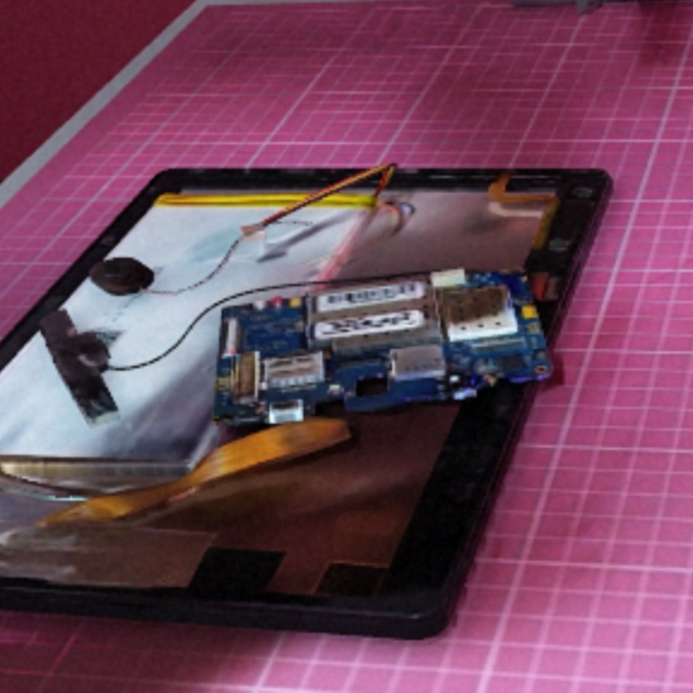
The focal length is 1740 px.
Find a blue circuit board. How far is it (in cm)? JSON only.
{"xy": [282, 383], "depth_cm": 47.9}
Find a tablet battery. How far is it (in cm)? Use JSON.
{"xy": [32, 427], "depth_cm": 48.2}
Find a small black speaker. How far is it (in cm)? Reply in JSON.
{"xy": [121, 275], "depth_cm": 55.1}
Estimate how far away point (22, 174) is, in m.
0.677
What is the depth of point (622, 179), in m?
0.607
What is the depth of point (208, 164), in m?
0.660
